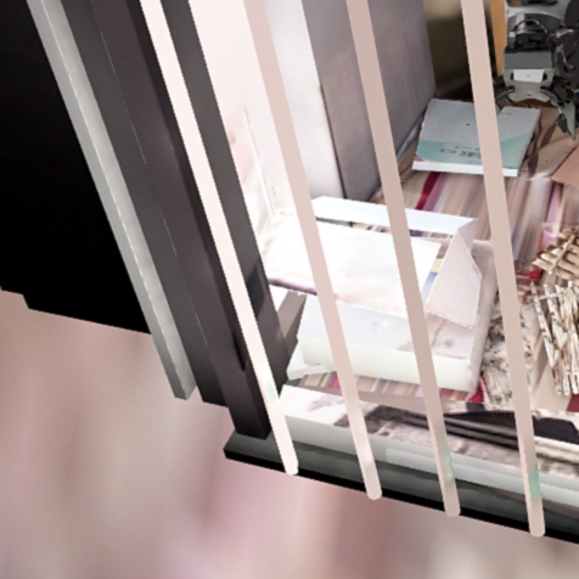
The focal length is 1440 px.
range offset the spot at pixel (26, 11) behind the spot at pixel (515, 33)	0.7 meters
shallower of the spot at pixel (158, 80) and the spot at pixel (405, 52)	the spot at pixel (158, 80)
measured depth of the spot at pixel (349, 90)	2.1 meters
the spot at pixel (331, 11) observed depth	2.0 meters
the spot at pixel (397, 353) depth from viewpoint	2.0 meters
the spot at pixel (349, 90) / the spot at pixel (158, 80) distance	0.6 meters
